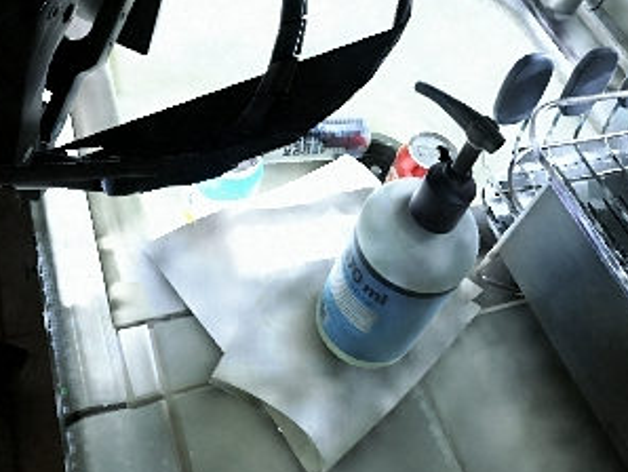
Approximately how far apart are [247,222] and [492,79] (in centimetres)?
41.0

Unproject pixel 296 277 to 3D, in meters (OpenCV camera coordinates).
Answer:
(-0.011, 0.027, 0.457)

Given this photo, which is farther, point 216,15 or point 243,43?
point 243,43

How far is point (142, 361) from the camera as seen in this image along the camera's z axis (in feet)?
1.338

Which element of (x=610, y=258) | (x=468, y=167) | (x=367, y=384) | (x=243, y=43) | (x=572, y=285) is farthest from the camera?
(x=243, y=43)

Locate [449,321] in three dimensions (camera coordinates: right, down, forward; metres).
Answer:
(0.093, 0.058, 0.463)

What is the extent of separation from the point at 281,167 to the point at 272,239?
308 mm

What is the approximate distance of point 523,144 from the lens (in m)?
0.724

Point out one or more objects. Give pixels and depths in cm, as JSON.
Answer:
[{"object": "white cloth", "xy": [287, 239], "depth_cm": 47.5}]

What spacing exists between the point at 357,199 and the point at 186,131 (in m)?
0.300

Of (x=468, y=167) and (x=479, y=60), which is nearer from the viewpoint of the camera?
(x=468, y=167)

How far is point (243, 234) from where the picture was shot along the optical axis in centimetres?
46.6

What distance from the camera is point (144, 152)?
21.4cm

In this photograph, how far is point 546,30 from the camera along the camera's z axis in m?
0.687

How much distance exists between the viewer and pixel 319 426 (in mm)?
373

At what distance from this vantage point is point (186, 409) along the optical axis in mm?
398

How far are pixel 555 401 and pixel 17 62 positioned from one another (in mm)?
400

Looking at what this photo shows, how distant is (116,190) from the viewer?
201mm
